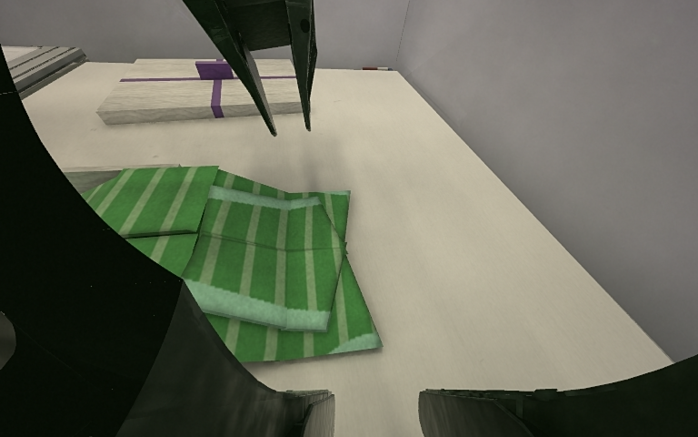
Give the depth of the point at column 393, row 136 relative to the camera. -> Approximately 377 millimeters
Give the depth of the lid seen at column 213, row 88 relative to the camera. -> Approximately 388 millimeters
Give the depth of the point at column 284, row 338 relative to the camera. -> Approximately 160 millimeters
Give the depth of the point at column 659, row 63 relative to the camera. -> Approximately 188 millimeters
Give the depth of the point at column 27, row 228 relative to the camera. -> Approximately 12 millimeters
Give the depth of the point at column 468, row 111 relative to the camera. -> Approximately 400 millimeters
